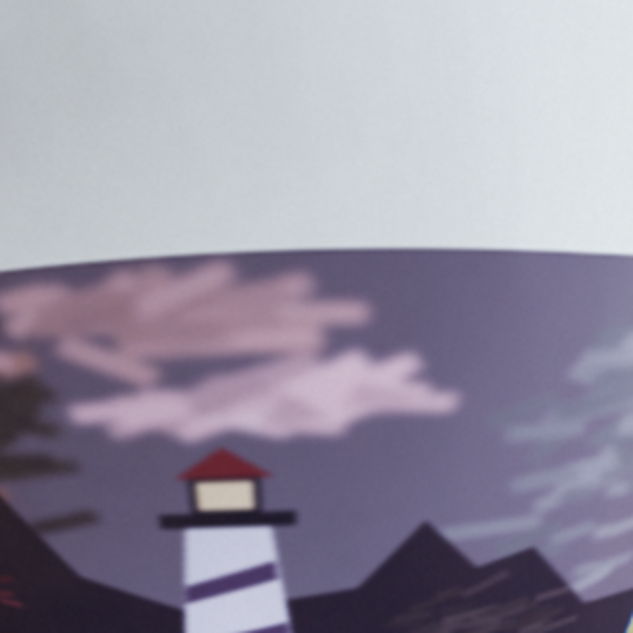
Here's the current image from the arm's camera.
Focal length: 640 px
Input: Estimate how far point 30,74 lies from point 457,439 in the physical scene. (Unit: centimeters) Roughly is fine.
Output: 2 cm
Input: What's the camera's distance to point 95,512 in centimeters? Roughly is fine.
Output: 3 cm
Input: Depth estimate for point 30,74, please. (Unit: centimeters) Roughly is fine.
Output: 2 cm
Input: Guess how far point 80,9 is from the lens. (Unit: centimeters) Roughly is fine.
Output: 2 cm
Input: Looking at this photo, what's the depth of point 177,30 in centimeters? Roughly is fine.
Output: 2 cm
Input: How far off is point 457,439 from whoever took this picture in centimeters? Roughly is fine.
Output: 3 cm
